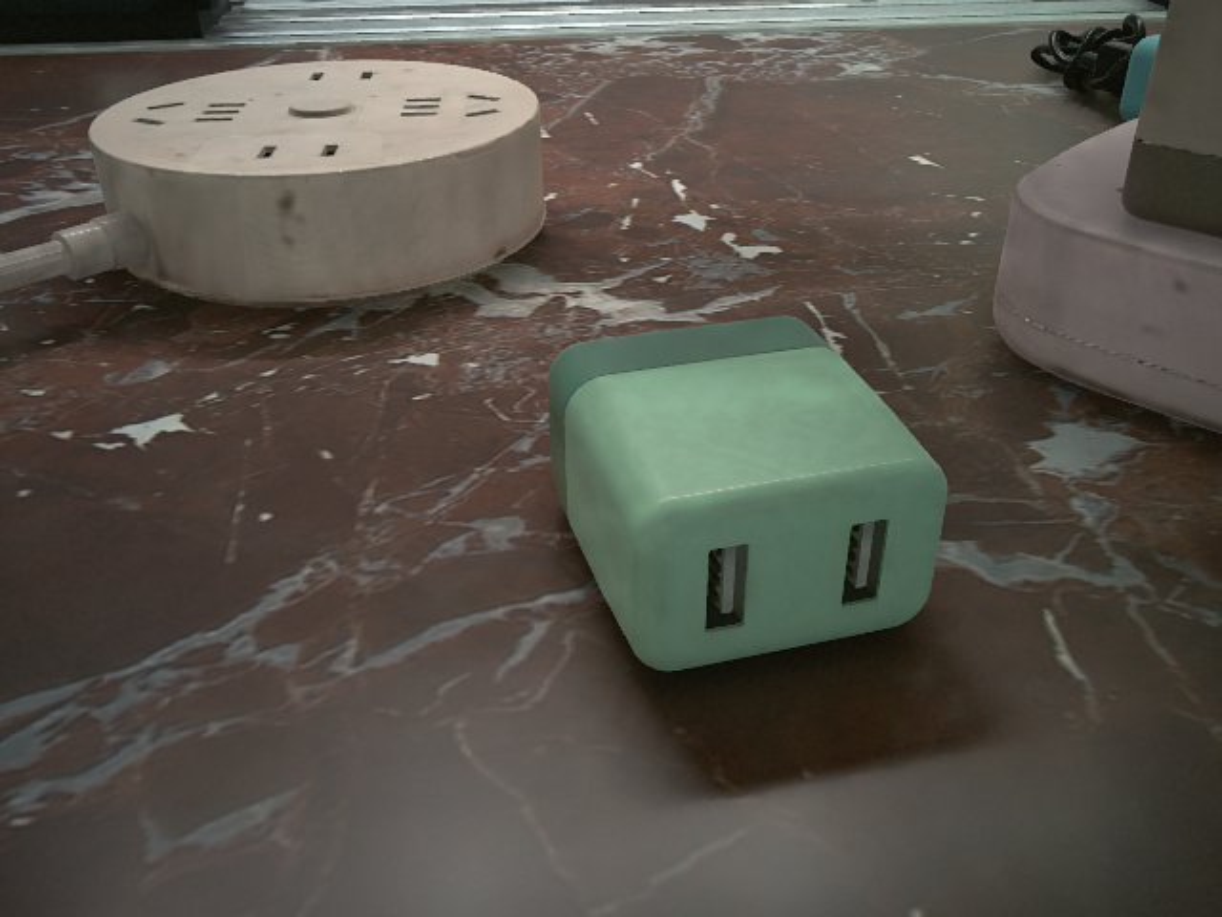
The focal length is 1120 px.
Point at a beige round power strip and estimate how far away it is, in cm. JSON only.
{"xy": [327, 149], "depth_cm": 23.5}
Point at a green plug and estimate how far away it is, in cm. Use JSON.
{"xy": [722, 484], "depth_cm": 12.9}
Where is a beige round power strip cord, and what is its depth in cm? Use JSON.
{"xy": [41, 256], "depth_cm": 21.9}
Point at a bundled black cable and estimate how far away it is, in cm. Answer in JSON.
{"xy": [1083, 69], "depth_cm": 37.1}
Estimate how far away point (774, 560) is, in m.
0.13
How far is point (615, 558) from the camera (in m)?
0.14
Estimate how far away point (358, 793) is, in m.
0.12
